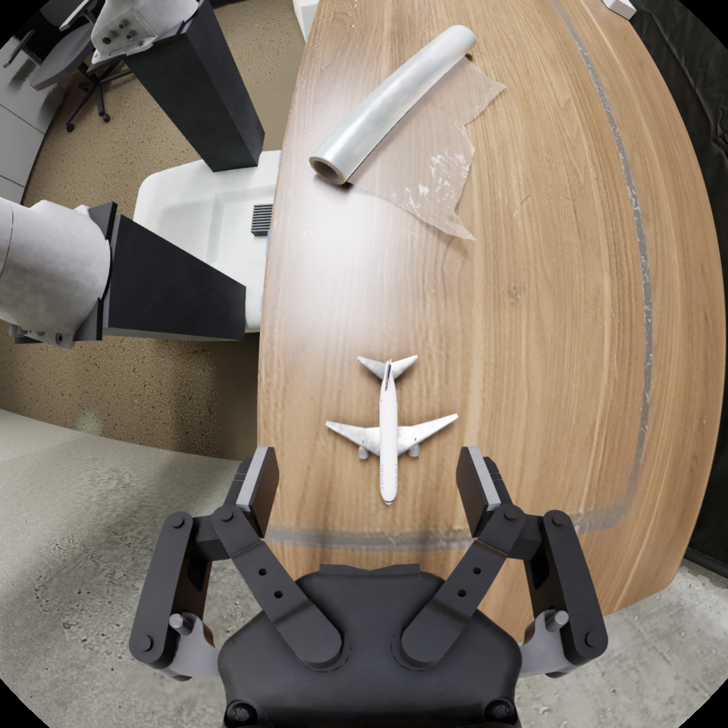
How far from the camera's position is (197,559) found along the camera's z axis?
99 mm

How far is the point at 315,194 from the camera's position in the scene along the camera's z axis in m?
0.31

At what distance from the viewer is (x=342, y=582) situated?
0.273 ft

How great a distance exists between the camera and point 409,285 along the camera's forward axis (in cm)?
31.3

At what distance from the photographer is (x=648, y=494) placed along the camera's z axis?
32.8 cm

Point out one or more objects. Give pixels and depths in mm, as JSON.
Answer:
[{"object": "clear plastic wrap", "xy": [429, 154], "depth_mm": 307}]

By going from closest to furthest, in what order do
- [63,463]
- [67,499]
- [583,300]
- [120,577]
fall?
1. [583,300]
2. [120,577]
3. [67,499]
4. [63,463]

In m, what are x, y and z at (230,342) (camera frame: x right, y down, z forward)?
(-0.494, -0.079, 1.160)

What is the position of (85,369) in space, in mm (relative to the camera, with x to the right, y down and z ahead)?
(-1283, 28, 1150)

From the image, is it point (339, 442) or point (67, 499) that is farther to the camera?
point (67, 499)

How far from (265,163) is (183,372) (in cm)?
82.1

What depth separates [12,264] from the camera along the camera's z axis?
0.541 ft

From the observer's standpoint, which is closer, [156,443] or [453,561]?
[453,561]

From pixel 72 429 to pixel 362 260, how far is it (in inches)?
67.33

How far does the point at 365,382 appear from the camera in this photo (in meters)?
0.32

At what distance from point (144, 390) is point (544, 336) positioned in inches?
54.71

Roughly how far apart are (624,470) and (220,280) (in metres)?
0.78

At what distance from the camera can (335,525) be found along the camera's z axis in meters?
0.32
